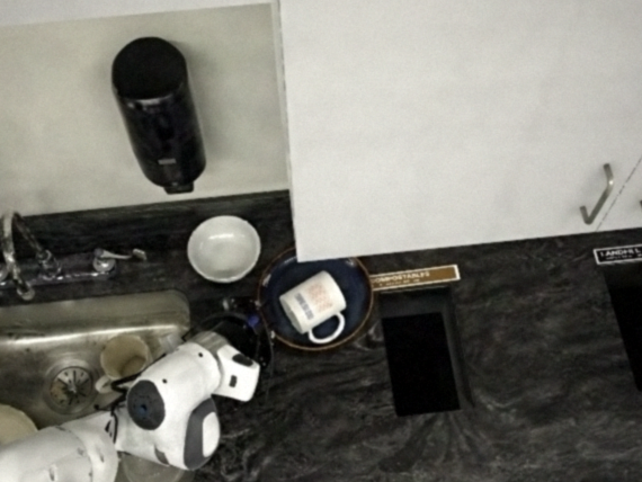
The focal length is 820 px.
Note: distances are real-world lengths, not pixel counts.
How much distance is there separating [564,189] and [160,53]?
58.1 cm

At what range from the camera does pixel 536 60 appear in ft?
2.589

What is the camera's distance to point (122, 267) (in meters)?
1.626

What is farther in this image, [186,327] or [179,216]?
[186,327]

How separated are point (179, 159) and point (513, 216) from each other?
509mm

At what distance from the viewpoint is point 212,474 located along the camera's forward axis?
144.0cm

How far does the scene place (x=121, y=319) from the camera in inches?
66.97

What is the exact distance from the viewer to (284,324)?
61.41 inches

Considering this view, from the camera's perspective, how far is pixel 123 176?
4.865 feet

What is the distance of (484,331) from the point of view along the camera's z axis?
1.560m

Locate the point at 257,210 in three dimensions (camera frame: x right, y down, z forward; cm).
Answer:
(-12.5, -6.1, 161.7)

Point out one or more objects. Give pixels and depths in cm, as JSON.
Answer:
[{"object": "faucet handle", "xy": [136, 258], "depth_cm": 154.5}, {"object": "sink strainer", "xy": [78, 385], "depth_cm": 169.5}, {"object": "white bowl", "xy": [219, 258], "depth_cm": 162.6}, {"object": "white printed mug", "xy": [322, 305], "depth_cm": 149.7}]

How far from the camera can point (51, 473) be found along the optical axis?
95.5cm

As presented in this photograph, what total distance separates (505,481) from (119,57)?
0.945 meters

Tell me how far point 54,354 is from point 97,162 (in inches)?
18.90

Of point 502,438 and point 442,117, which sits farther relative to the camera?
point 502,438

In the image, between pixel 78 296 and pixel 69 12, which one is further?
pixel 78 296

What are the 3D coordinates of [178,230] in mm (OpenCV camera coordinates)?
(-285, -21, 1652)
